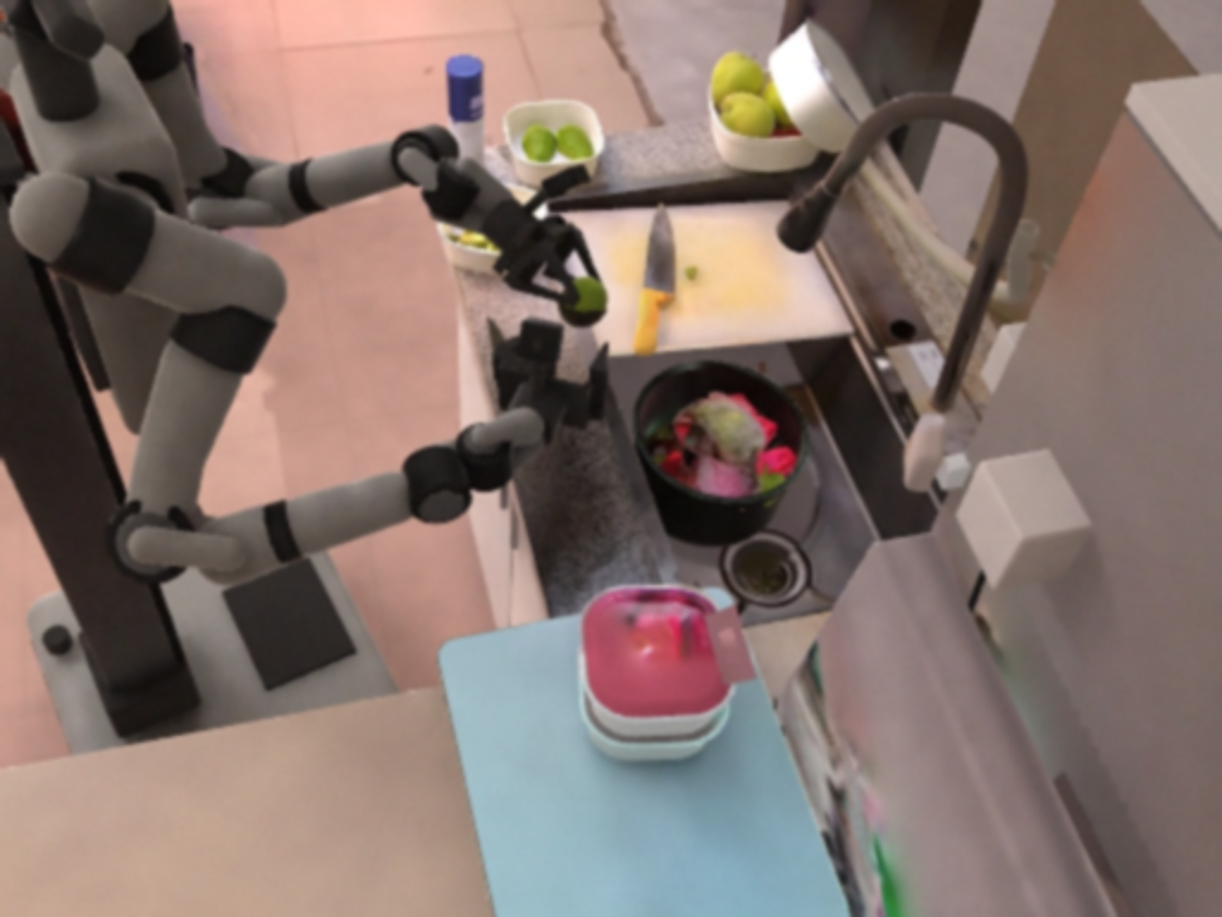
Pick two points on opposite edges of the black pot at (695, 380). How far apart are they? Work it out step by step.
True size: about 24.7 cm
Edges: (693, 360), (756, 534)
Apparent size = sqrt((756 - 693)^2 + (534 - 360)^2) = 185 px
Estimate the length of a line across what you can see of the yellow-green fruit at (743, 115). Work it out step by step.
True size: about 7.6 cm
Edges: (718, 115), (772, 115)
Apparent size = 772 - 718 = 54 px
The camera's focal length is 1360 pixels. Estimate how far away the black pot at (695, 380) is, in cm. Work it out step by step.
Distance from the camera = focal length * true size / apparent size = 1360 * 24.7 / 185 = 181.6 cm
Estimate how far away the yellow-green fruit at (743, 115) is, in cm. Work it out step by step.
Distance from the camera = focal length * true size / apparent size = 1360 * 7.6 / 54 = 191.4 cm
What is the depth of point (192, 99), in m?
1.547
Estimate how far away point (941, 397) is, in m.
1.672
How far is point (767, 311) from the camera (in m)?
1.828
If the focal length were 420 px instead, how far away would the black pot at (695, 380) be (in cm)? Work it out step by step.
Distance from the camera = focal length * true size / apparent size = 420 * 24.7 / 185 = 56.1 cm
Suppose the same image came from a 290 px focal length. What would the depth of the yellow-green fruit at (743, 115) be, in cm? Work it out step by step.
Distance from the camera = focal length * true size / apparent size = 290 * 7.6 / 54 = 40.8 cm
